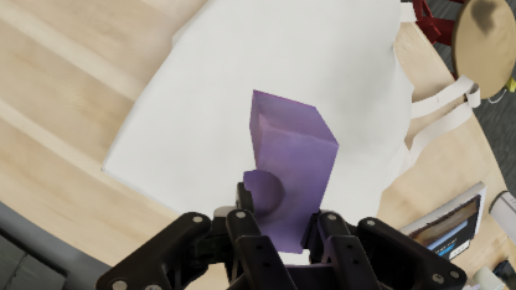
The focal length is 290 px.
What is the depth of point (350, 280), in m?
0.075
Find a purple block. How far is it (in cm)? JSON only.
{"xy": [289, 143], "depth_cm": 11.1}
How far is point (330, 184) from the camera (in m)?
0.265
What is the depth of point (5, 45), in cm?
27.7
